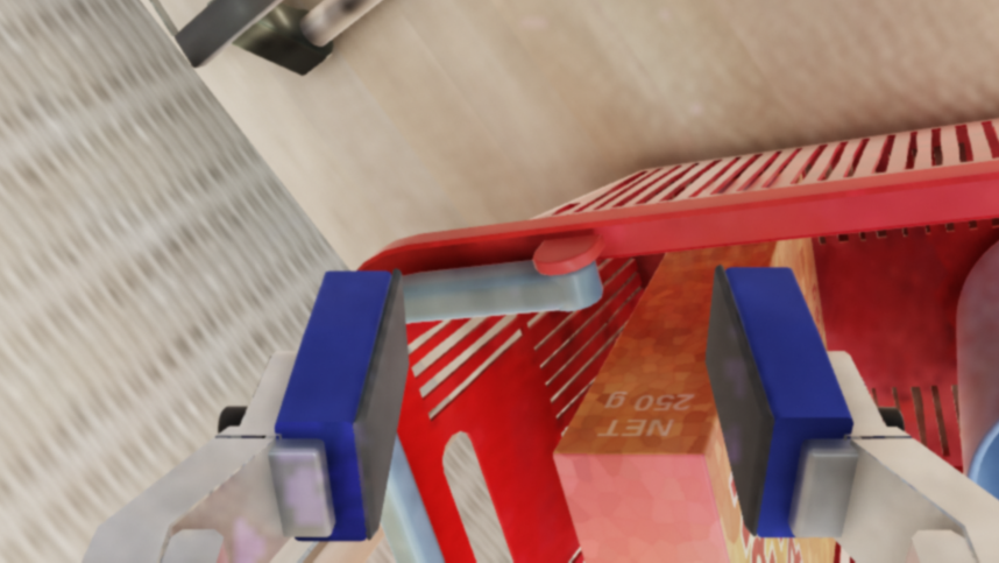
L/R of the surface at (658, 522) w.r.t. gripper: right
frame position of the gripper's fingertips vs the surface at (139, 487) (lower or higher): higher
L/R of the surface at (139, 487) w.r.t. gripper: left
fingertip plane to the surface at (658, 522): 2.4 cm
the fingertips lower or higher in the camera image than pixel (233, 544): higher
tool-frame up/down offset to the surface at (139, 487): down: 21.3 cm
